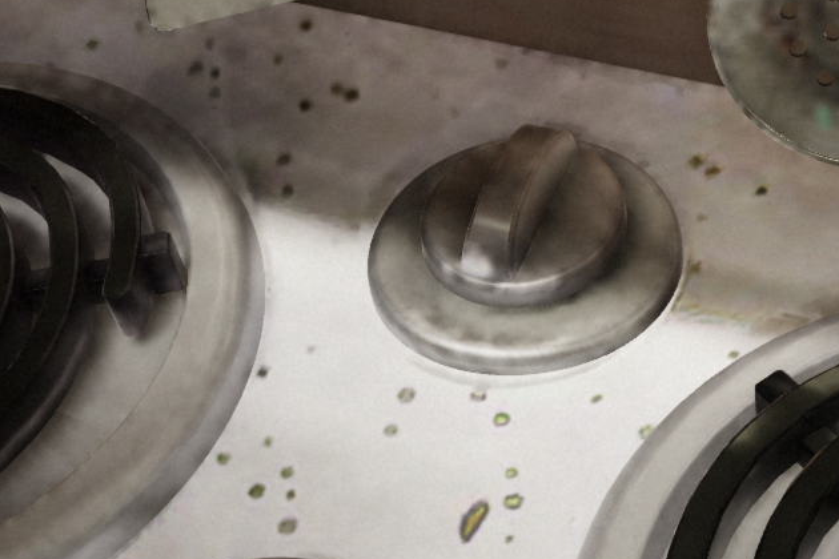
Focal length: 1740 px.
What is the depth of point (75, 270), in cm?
29.1
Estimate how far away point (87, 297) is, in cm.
29.4
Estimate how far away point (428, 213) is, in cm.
29.8
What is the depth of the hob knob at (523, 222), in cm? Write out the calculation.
True size: about 3.6 cm
Endpoints: (433, 275), (613, 171)
Size in the image = sqrt((613 - 433)^2 + (275 - 171)^2) = 208 px
Distance from the camera = focal length * true size / size in the image = 1740 * 3.6 / 208 = 30.1 cm
